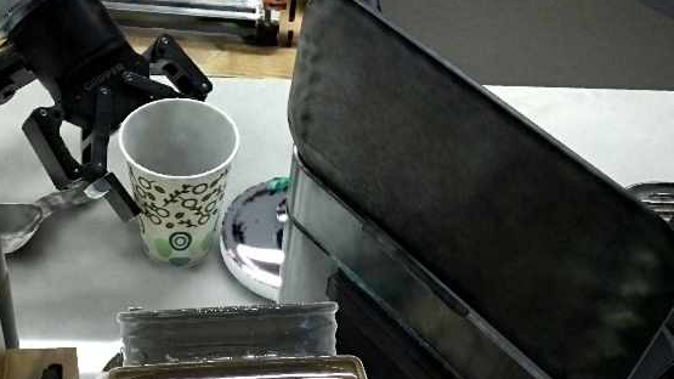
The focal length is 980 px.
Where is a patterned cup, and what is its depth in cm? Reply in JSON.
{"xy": [168, 173], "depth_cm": 79.0}
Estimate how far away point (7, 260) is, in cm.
77.4
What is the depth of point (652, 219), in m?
0.399
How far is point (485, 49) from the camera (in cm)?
250.5
